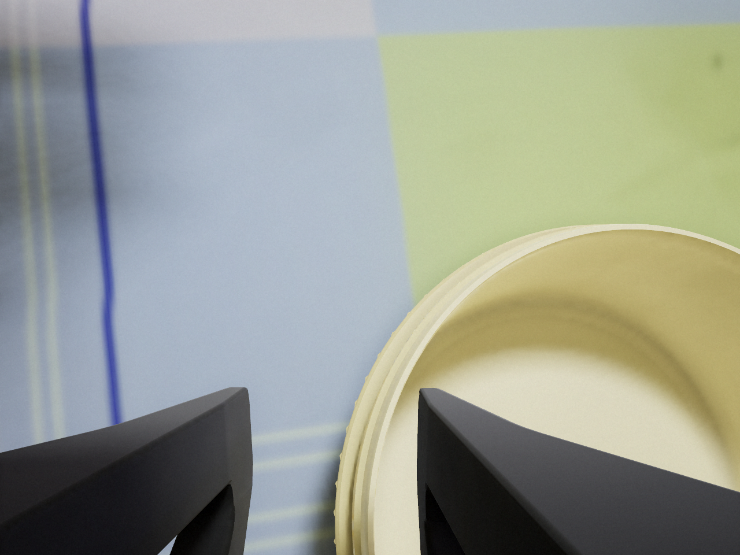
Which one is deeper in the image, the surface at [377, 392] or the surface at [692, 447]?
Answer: The surface at [692, 447]
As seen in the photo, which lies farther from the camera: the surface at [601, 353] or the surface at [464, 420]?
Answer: The surface at [601, 353]
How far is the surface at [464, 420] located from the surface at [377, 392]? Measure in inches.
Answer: 3.1 inches
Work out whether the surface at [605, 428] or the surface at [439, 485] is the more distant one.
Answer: The surface at [605, 428]
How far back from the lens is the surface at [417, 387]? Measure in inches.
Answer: 7.6 inches
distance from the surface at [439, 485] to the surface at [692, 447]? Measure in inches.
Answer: 5.9 inches
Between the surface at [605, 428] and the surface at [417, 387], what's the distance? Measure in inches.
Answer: 2.0 inches
